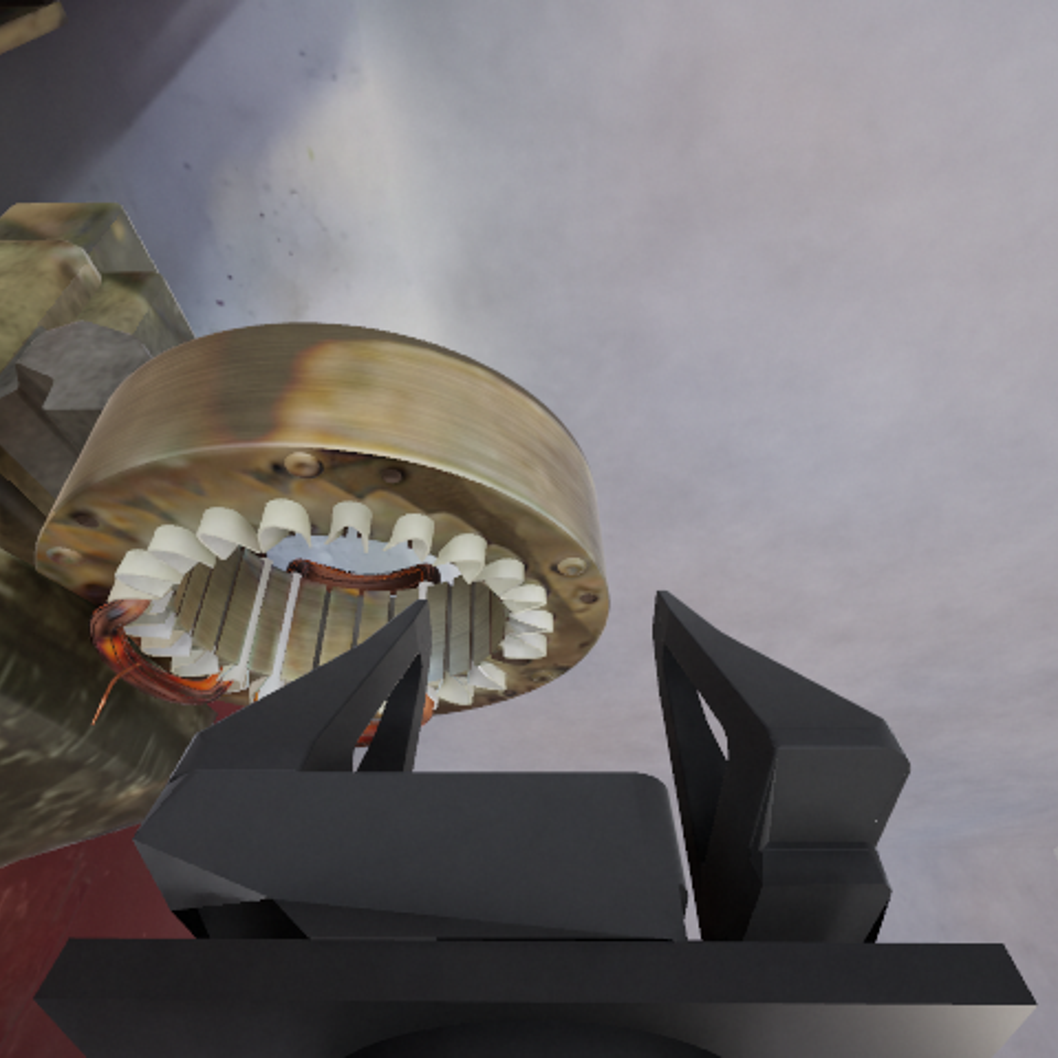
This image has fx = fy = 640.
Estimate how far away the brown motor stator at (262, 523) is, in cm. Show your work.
Physical size ≈ 12.0 cm
Opposite edges: (44, 523), (598, 523)
Size in the image = 598 - 44 = 554 px
Distance = focal length × physical size / size in the image = 640 × 12.0 / 554 = 13.9 cm
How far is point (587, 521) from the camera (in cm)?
16.0
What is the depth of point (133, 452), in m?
0.124
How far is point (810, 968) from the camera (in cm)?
6.7
